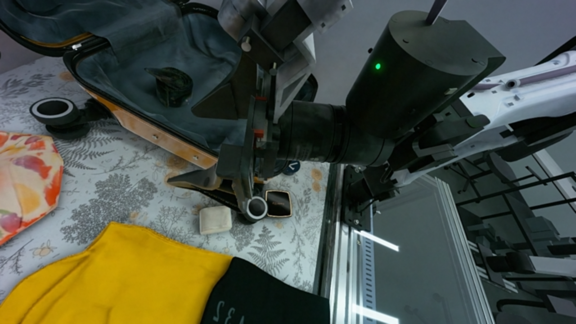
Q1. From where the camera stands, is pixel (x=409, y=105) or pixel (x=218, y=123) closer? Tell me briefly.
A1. Closer: pixel (x=409, y=105)

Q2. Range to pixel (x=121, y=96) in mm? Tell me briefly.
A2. 320 millimeters, roughly.

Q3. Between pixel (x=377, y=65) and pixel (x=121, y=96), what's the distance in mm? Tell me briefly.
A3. Approximately 403 millimeters.

